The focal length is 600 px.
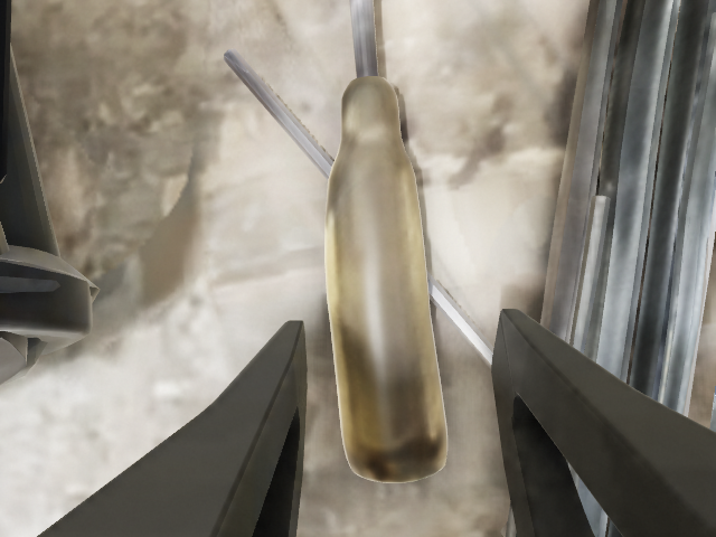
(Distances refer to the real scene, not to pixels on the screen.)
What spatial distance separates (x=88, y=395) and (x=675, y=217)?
0.126 meters

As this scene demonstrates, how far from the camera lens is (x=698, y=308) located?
100mm

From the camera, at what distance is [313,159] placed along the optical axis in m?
0.124

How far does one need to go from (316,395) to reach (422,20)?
0.081 metres

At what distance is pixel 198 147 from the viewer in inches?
5.18

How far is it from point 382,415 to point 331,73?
0.071m

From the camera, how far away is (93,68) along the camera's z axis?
13.5 cm

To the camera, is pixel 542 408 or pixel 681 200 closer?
pixel 542 408

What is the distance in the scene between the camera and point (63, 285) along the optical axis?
0.090m

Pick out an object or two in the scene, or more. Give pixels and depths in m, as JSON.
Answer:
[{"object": "amber small screwdriver", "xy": [382, 251], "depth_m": 0.107}, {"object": "thin metal rod", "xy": [245, 69], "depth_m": 0.125}]

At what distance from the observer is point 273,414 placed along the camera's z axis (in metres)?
0.072

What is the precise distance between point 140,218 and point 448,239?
0.068 m

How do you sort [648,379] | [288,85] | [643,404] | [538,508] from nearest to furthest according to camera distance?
[643,404], [538,508], [648,379], [288,85]

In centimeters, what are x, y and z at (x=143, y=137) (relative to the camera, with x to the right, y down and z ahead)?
(-4.7, -2.9, 13.4)

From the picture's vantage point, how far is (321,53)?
5.00 inches

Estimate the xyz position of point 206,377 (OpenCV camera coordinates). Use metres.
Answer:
(-0.033, 0.024, 0.133)

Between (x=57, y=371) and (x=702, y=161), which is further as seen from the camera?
(x=57, y=371)

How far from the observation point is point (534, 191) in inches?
4.76
